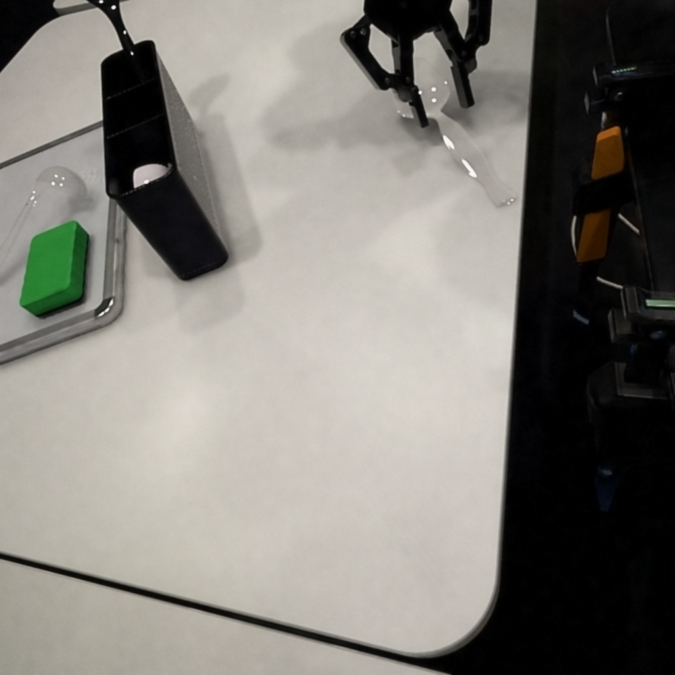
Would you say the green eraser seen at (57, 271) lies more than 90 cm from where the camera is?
No.
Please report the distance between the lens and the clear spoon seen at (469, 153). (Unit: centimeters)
Roughly 48.9 cm.
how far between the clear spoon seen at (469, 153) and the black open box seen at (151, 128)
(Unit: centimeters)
Roughly 29.2 cm.
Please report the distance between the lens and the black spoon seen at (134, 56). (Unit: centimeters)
Roughly 57.1 cm.
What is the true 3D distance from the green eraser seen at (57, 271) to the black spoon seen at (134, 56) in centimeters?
Roughly 25.0 cm.
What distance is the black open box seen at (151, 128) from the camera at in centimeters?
Roughly 48.3 cm.
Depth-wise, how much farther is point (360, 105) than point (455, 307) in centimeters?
Roughly 17.9 cm.
